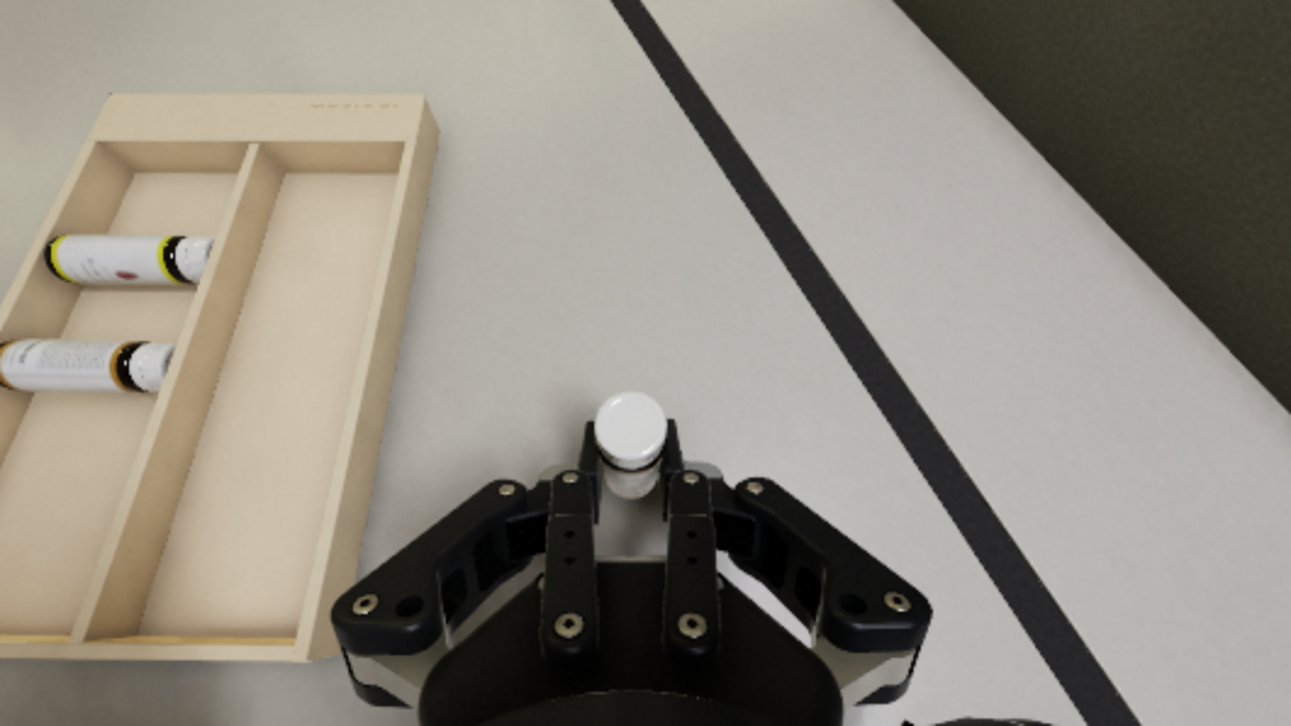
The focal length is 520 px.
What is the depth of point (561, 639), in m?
0.101
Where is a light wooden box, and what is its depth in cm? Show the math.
Location: (213, 461)
Opposite edges: (89, 660), (197, 95)
Size in the image = √((197 - 89)² + (660 - 95)²) = 575 px
Real size ≈ 27.7 cm
Depth = focal length × real size / size in the image = 520 × 27.7 / 575 = 25.1 cm
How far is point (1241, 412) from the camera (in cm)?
24.3
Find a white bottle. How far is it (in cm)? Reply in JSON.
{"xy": [629, 481], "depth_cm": 18.6}
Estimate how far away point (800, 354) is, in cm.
25.6
